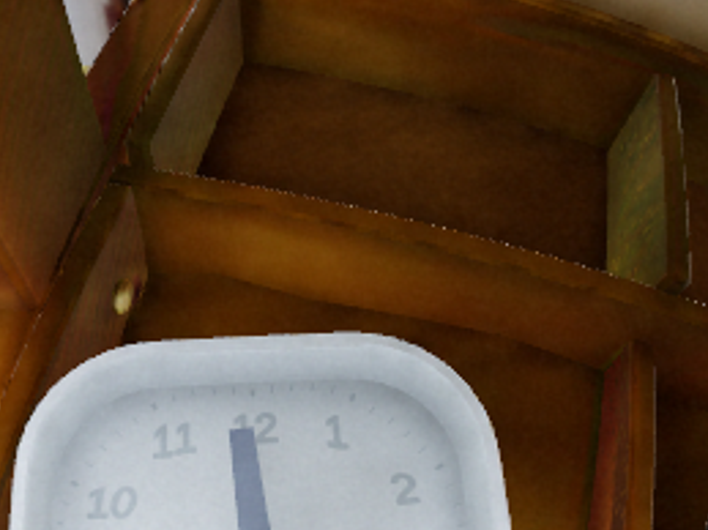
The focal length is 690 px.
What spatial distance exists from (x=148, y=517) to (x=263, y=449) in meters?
0.025

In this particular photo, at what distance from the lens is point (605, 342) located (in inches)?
6.63

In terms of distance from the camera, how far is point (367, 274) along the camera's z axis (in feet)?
0.552

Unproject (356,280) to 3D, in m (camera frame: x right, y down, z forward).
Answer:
(0.001, 0.004, 0.171)

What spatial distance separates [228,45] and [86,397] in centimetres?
12.3

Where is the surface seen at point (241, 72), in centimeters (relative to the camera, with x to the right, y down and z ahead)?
(-3.5, -6.5, 22.3)

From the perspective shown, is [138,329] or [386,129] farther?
[386,129]

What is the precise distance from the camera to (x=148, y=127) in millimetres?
156

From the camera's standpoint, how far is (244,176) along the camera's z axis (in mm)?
201

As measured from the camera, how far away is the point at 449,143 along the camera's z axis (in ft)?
0.707

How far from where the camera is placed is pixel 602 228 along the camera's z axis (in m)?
0.207

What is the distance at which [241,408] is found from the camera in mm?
130

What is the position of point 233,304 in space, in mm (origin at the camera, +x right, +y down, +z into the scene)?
(-31, 10, 177)

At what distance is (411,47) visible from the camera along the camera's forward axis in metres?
0.207

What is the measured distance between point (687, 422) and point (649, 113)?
0.288 ft

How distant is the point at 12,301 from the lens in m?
0.131

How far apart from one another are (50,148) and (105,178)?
2.9 centimetres

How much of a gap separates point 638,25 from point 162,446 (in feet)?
0.553

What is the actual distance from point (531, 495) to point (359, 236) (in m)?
0.075
